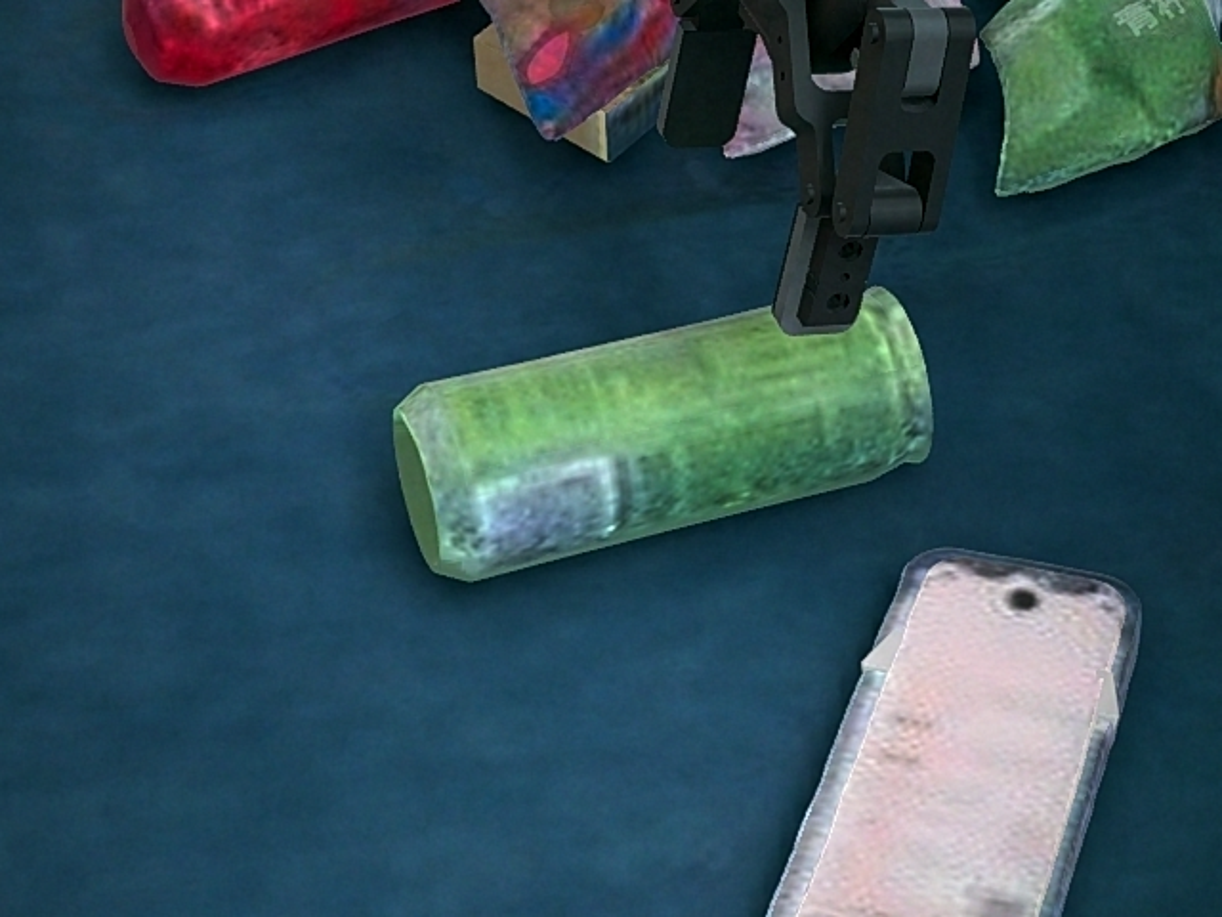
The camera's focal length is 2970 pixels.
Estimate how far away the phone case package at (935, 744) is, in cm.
76.8
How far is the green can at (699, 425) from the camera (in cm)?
85.2
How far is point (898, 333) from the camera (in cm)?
84.5
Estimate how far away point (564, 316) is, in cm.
93.8
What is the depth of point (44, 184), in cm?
100.3
